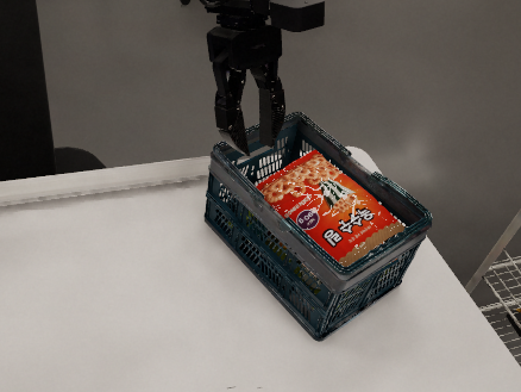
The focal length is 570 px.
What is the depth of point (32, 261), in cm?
89.8
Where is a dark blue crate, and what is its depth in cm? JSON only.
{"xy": [299, 242], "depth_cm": 79.2}
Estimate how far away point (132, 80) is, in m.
2.61
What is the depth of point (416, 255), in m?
1.01
